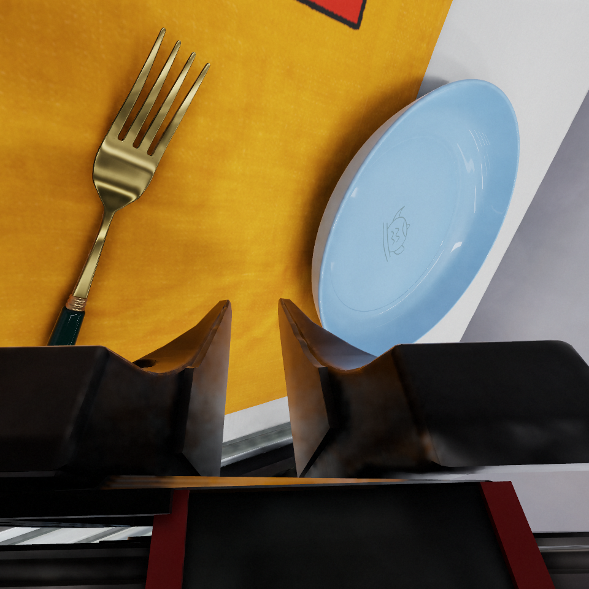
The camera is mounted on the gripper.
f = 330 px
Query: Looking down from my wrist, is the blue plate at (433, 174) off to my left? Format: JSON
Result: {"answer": false}
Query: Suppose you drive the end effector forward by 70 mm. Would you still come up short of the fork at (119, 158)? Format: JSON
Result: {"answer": false}
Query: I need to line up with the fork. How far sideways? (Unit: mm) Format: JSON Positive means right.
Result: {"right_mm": -57}
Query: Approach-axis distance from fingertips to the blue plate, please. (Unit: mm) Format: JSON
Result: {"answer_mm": 129}
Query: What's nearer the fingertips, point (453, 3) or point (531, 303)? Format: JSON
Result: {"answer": "point (453, 3)"}
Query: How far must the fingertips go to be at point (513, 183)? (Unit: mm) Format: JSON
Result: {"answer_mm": 248}
